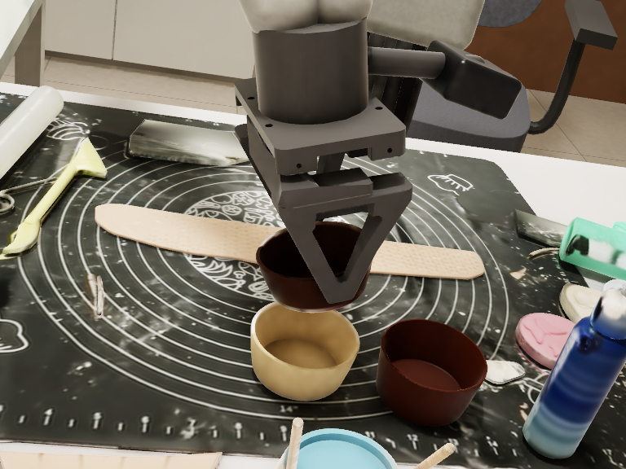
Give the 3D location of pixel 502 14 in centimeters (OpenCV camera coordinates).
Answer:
(42.6, -49.6, 183.4)

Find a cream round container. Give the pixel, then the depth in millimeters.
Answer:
[294,352], 498 millimeters

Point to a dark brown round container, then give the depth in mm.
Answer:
[417, 360], 514 mm

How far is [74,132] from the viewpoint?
2.256 ft

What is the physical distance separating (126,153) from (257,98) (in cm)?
27.4

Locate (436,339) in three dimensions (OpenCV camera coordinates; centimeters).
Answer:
(7.7, 6.5, 50.7)

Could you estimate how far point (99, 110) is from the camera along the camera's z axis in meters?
0.73

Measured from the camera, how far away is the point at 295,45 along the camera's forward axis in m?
0.38

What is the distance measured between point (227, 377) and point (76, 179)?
235mm

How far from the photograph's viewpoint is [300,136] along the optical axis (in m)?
0.39

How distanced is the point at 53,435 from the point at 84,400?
0.03m

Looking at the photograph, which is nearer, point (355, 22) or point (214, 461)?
point (355, 22)

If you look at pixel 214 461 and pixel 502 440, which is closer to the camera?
pixel 214 461

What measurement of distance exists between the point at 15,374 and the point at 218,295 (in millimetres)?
142

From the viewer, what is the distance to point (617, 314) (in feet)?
1.37

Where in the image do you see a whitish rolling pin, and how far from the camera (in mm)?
[19, 132], 616 mm

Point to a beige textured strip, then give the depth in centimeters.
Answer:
(179,230), 58.8 centimeters

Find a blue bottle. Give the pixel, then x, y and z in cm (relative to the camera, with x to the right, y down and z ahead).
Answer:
(577, 381), at (14.2, 7.9, 43.9)

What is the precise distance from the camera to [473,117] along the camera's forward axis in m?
1.61

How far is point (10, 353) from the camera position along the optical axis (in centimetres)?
45.7

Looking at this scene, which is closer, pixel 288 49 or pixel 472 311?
pixel 288 49

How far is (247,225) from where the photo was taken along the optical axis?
611 mm
